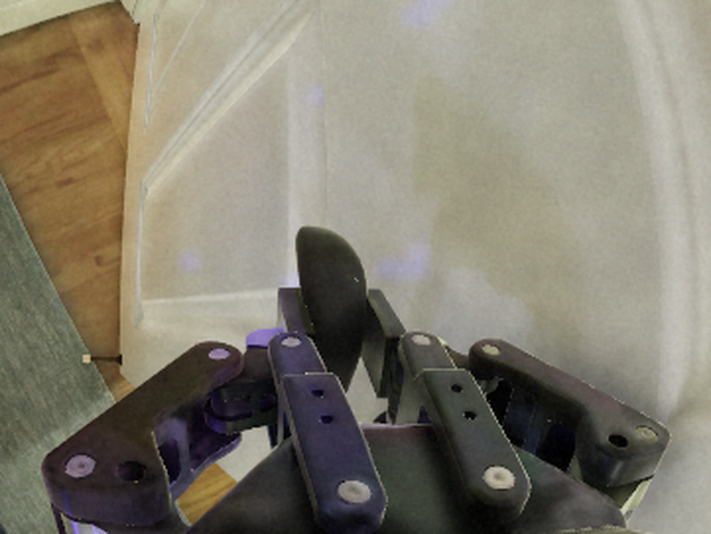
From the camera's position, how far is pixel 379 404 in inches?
8.58

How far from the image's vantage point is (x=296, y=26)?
32.5 cm

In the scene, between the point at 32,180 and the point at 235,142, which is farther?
the point at 32,180

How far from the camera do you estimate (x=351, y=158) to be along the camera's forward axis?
247 mm

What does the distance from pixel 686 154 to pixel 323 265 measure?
0.377ft

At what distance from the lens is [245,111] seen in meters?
0.38

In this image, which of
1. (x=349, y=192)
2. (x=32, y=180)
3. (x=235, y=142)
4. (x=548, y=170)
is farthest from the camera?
(x=32, y=180)

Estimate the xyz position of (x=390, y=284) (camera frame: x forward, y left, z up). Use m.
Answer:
(0.217, -0.015, -0.008)

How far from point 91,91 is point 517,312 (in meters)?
1.08

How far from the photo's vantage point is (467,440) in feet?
0.28

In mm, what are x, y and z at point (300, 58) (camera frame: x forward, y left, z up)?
(308, 32, 136)

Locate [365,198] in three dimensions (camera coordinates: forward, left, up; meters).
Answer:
(0.236, -0.005, 0.032)

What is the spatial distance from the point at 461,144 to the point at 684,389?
115 millimetres

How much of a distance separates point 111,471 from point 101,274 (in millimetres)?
987

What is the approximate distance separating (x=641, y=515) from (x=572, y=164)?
0.10 m

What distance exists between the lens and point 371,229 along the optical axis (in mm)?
231

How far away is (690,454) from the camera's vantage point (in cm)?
10.5

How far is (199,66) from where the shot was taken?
0.50 meters

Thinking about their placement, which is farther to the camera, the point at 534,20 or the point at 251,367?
the point at 534,20

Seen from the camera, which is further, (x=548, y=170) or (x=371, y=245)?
(x=371, y=245)

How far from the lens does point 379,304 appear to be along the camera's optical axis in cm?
15.9

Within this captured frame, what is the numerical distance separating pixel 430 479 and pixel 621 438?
4.7 centimetres

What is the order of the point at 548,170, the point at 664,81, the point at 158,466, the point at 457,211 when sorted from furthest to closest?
the point at 457,211 > the point at 548,170 > the point at 664,81 > the point at 158,466
